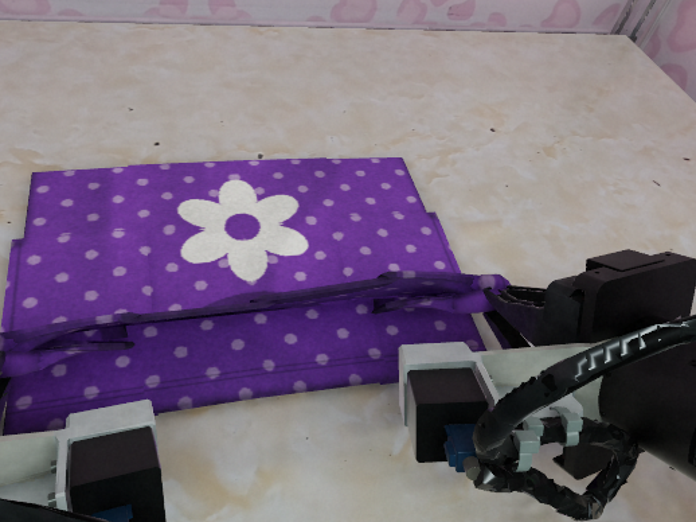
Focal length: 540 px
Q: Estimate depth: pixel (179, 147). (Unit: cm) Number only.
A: 48
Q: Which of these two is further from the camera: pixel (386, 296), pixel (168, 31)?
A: pixel (168, 31)
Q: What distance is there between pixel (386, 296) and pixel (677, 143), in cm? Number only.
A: 43
